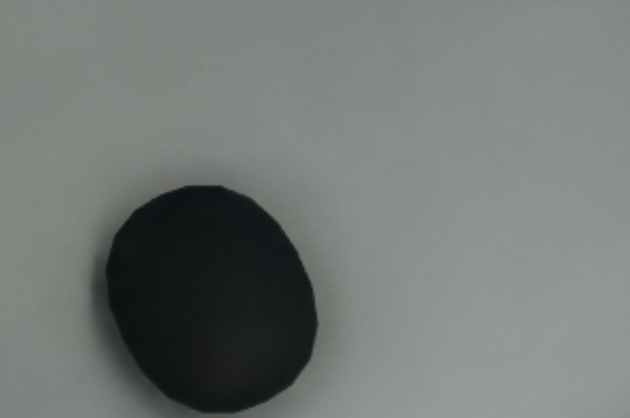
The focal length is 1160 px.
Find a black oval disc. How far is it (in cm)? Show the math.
Pixel: (246, 281)
Endpoints: (152, 200), (271, 398)
Size in pixels = sqrt((271 - 152)^2 + (398 - 200)^2) = 231 px
True size ≈ 5.8 cm
Distance from the camera = focal length * true size / size in pixels = 1160 * 5.8 / 231 = 29.1 cm
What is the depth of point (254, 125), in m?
0.319
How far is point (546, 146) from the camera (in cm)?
31.9
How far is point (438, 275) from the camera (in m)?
0.310
